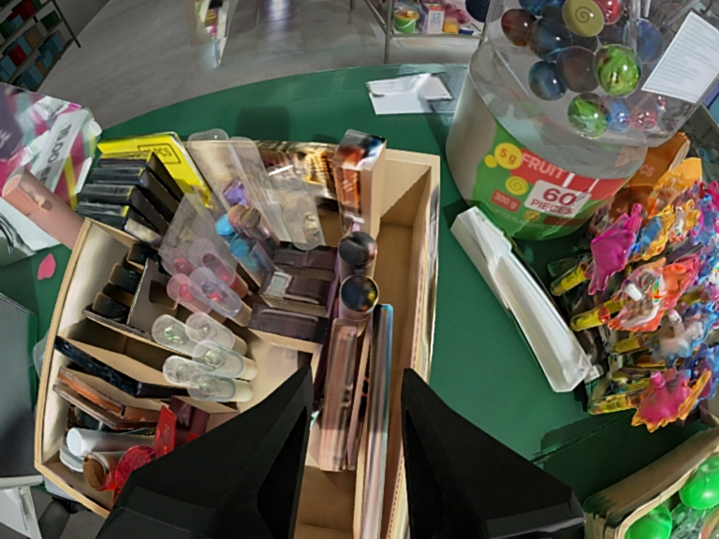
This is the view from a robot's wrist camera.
1. Do you think the lip balm near (227, 300) or the dark-capped tube near (359, 296) is closer to the camera?
the dark-capped tube
2. Which is the far one, the spot at pixel (506, 209) or the spot at pixel (646, 283)?
the spot at pixel (506, 209)
3. Quick one: depth of the spot at pixel (386, 173) (cm)?
21.8 cm
4. Okay, the spot at pixel (319, 262) versus the spot at pixel (437, 238): which one's closer to the camera?
the spot at pixel (437, 238)
5. Give the 3D distance separating the lip balm near (227, 300) and the dark-capped tube near (359, 296). Use cm.
9.6 cm
6. What's the camera's distance to the spot at pixel (398, 163) (cm)?
20.6 cm
